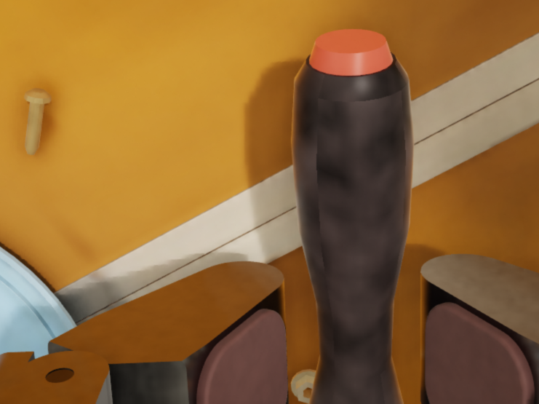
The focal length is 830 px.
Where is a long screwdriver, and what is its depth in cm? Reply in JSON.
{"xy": [360, 129], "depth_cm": 15.9}
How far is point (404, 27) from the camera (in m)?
0.213
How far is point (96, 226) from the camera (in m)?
0.230
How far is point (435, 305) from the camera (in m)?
0.184
